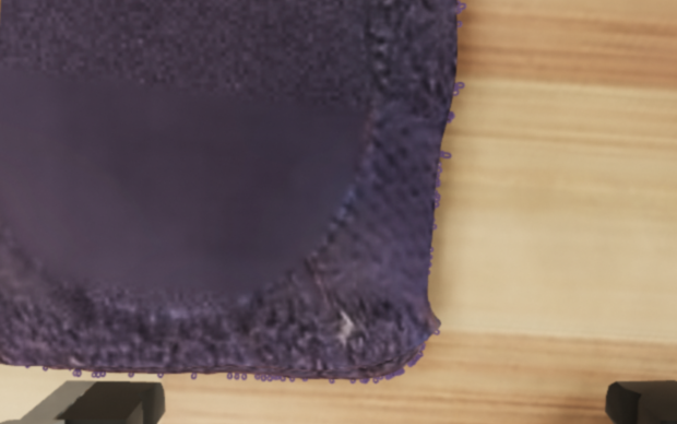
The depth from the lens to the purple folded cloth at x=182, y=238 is 13.4 cm.
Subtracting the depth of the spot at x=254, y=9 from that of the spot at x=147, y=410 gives -3.2 cm.
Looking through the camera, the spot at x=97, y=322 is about 13.5 cm away.
